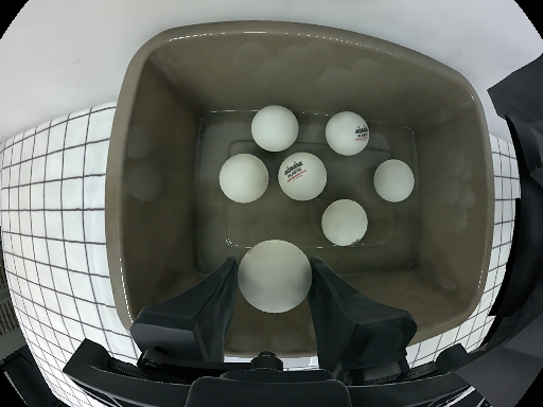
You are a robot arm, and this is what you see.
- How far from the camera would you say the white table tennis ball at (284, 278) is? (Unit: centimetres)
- I'd say 9.5 centimetres.
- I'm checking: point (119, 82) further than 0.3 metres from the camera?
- No
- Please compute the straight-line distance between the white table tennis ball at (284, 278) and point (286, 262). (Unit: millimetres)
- Roughly 8 millimetres in a straight line.
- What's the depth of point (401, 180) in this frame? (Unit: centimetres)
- 16.4 centimetres.
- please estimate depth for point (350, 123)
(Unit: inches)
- Roughly 6.4 inches.
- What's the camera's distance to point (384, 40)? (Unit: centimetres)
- Looks like 11.6 centimetres.
